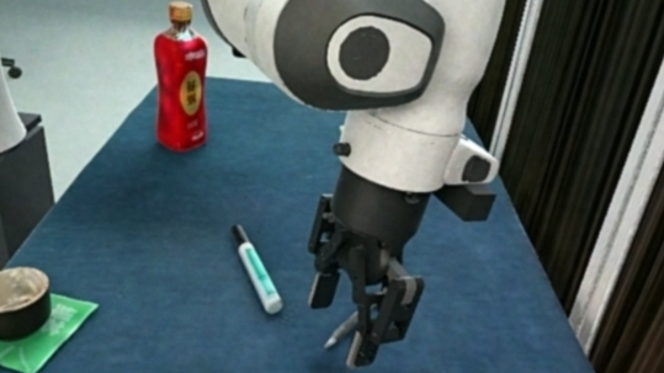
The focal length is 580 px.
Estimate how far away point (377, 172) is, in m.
0.411
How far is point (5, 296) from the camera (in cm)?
53.9
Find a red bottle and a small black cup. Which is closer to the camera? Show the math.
Red bottle: at (180, 96), depth: about 82.8 cm
Small black cup: at (11, 296), depth: about 54.2 cm
Depths: 54.2 < 82.8
Closer to the camera: small black cup
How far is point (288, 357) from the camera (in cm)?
54.5
